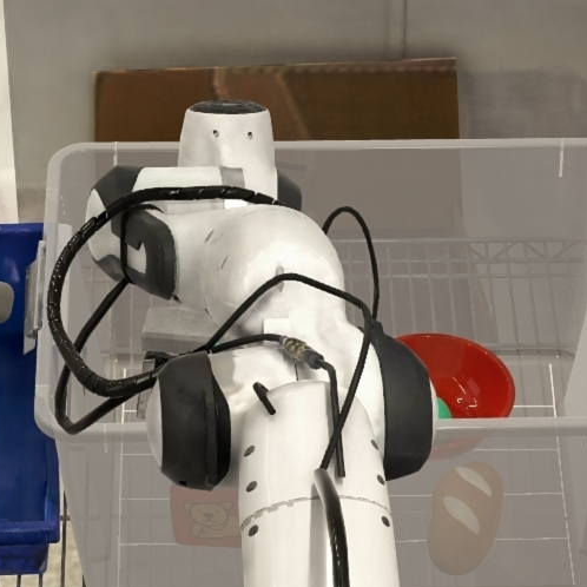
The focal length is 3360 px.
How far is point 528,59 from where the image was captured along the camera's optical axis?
405.5cm

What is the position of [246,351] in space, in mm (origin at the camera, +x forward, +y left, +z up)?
(2533, 35, -44)

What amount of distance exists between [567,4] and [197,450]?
1628 millimetres

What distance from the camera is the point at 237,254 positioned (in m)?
2.58

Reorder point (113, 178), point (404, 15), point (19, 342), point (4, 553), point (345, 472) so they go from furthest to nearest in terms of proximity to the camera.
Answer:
point (404, 15)
point (19, 342)
point (4, 553)
point (113, 178)
point (345, 472)

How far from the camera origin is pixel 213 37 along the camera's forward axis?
4052mm

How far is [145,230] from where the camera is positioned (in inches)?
107.52

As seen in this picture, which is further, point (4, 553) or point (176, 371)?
point (4, 553)

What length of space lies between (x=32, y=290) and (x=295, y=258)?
53.3 centimetres

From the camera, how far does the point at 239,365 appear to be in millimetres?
2514

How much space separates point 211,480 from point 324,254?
20.8cm

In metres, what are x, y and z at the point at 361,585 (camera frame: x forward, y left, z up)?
(2.355, -0.047, -0.204)

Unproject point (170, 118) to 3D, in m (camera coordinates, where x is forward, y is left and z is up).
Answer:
(4.047, 0.148, 0.210)

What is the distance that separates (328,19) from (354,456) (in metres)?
1.69

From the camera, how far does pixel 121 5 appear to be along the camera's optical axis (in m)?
4.03

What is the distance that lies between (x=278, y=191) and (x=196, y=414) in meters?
0.43

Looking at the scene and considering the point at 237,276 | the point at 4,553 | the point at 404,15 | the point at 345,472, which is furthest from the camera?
the point at 404,15

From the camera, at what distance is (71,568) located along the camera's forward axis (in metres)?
4.08

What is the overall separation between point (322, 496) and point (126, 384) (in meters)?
0.31

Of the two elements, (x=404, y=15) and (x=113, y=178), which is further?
(x=404, y=15)

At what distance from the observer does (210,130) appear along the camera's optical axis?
9.612 feet

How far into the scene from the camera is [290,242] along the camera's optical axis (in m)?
2.56
